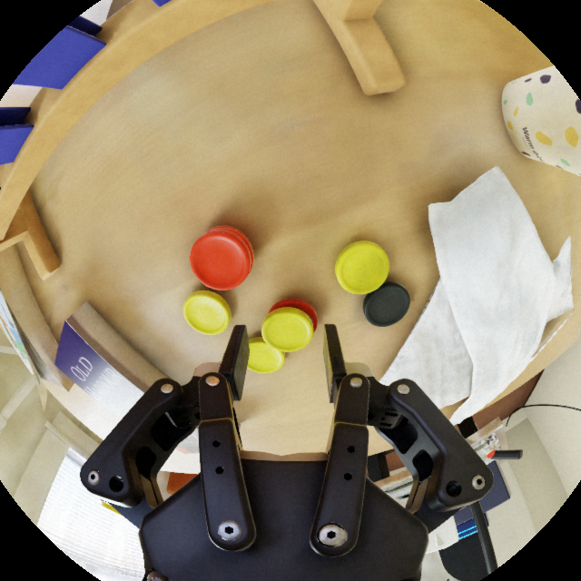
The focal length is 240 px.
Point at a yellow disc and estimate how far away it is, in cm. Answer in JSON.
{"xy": [275, 329], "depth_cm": 14.2}
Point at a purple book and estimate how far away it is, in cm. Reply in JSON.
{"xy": [114, 359], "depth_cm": 14.5}
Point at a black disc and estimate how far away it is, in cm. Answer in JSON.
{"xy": [377, 309], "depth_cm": 14.3}
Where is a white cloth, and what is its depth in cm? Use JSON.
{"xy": [475, 347], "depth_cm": 14.1}
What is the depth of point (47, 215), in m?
0.110
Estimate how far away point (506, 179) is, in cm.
7.8
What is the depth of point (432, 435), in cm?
6.0
